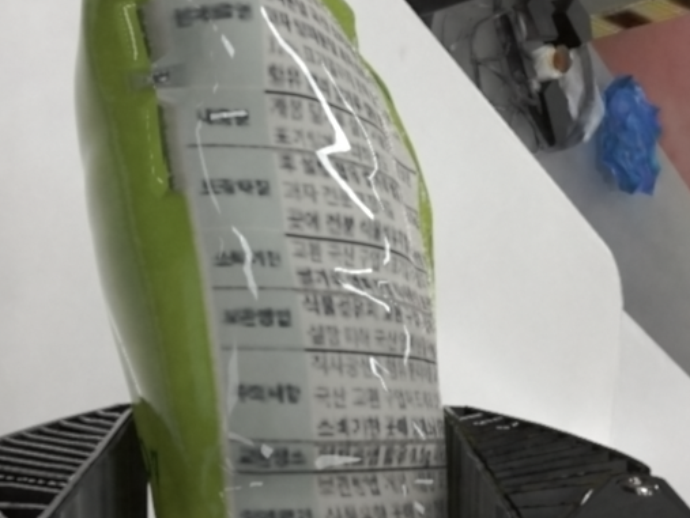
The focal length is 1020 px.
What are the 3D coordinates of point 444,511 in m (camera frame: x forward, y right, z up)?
(0.166, 0.016, -0.041)

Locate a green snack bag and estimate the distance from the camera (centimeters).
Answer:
(289, 177), 14.9 centimeters

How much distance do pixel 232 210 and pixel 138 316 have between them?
0.022 meters

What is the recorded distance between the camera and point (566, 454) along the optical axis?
160 mm

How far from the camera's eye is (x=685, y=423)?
1028 mm

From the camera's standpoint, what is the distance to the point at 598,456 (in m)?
0.159

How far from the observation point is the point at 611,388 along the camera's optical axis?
0.782 meters

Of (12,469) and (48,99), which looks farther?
(48,99)

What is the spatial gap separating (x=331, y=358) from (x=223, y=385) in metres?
0.016

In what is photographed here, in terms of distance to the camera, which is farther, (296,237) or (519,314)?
(519,314)

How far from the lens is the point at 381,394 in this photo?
153mm

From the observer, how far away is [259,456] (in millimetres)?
141

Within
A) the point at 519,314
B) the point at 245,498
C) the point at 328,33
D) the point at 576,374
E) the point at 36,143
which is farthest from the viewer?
the point at 576,374

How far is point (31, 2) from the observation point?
38.4 centimetres

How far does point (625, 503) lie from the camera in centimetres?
13.8

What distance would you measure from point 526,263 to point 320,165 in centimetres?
55.6

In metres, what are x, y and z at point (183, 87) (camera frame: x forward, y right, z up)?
(0.146, -0.023, 0.025)

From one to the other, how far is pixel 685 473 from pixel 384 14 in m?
0.627
